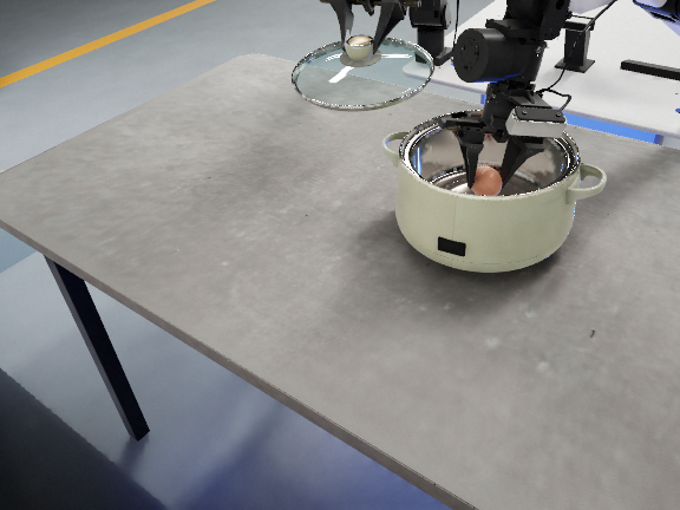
deeper of the clear glass lid at (x=405, y=63) and the point at (x=298, y=403) ... The clear glass lid at (x=405, y=63).
larger camera distance the point at (x=490, y=155) or the point at (x=142, y=423) ... The point at (x=142, y=423).
3D dist the point at (x=83, y=346) to the clear glass lid at (x=405, y=63) ... 1355 mm.
closer to viewer the point at (x=129, y=329) vs the point at (x=482, y=333) ... The point at (x=482, y=333).
real distance the point at (x=482, y=333) to the point at (x=142, y=423) ... 1088 mm.
distance camera to the point at (x=83, y=346) ... 1840 mm.
